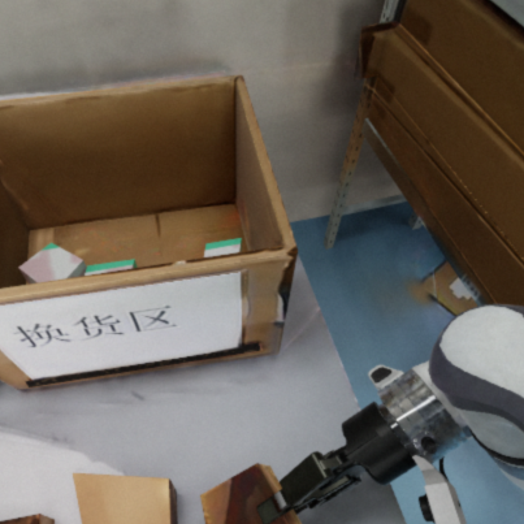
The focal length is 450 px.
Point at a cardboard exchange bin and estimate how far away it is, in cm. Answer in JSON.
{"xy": [94, 163], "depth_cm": 75.3}
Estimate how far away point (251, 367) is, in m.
0.715
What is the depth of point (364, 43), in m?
1.086
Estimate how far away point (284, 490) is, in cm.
46.8
